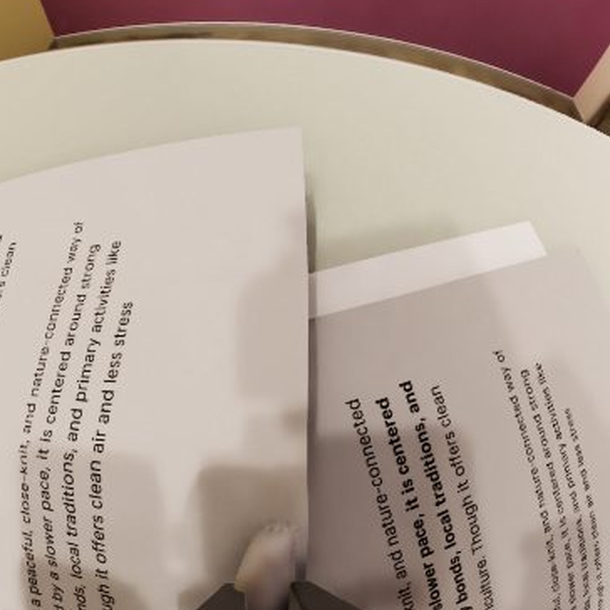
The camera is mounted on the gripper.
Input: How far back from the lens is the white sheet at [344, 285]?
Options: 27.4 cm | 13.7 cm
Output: 13.7 cm
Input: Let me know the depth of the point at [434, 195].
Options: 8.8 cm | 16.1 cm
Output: 16.1 cm
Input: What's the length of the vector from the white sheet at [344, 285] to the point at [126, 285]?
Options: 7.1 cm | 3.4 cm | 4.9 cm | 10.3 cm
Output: 7.1 cm
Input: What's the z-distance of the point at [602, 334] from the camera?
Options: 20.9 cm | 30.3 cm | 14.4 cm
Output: 14.4 cm
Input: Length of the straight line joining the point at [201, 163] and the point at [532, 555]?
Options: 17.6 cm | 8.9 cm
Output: 17.6 cm
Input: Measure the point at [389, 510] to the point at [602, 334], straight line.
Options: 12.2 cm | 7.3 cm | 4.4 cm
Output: 12.2 cm
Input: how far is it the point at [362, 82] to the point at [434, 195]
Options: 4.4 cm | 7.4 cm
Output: 7.4 cm
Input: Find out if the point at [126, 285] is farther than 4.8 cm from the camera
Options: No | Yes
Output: Yes
